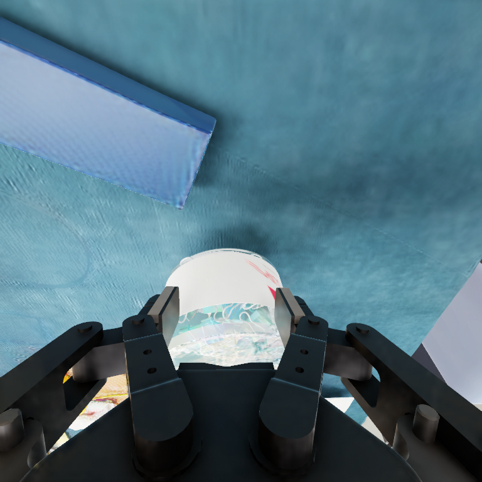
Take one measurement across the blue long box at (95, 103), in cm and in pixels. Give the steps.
Actual span ≈ 6.0 cm
Endpoints: (66, 166), (111, 70)
Apparent span = √((111 - 66)² + (166 - 70)²) = 106 px
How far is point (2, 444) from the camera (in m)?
0.06
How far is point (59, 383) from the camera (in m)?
0.08
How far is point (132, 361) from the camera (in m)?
0.07
